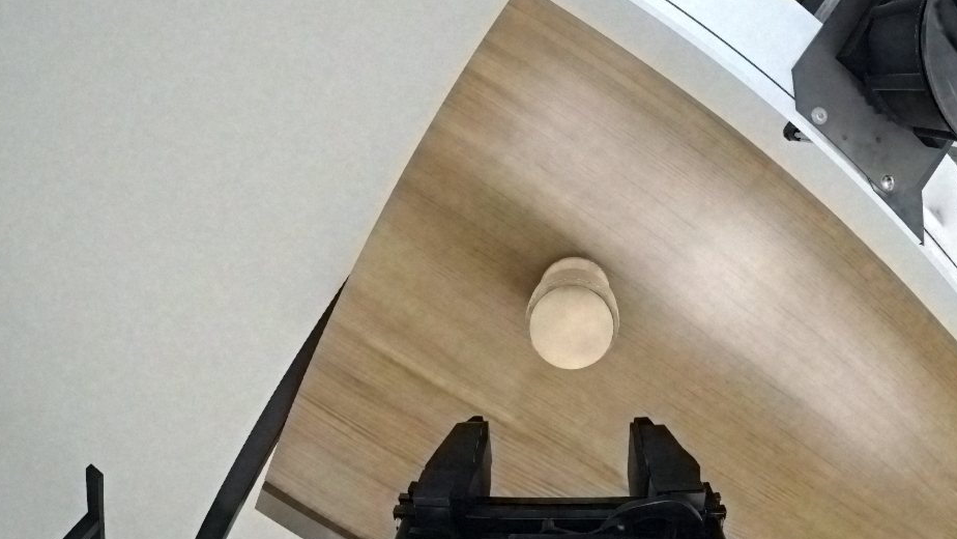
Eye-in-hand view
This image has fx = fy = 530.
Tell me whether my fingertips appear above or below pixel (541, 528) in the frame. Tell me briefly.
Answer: The fingertips appear above pixel (541, 528) in the frame.
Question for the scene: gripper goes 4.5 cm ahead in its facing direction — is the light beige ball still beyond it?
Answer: Yes
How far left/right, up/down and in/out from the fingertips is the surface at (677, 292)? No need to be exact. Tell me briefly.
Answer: 7 cm to the right, 2 cm up and 13 cm forward in the gripper frame.
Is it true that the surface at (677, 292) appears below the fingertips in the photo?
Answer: No.
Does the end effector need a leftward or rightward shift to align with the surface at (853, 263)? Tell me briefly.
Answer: Pretty sure it's right.
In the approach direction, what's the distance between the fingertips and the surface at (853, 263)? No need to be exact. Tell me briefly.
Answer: Estimated 13 cm.
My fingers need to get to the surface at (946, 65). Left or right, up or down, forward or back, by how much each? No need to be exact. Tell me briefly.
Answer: Roughly 18 cm to the right, 16 cm up and 4 cm forward.
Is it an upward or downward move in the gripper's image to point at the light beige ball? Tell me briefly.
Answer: In the picture, up.
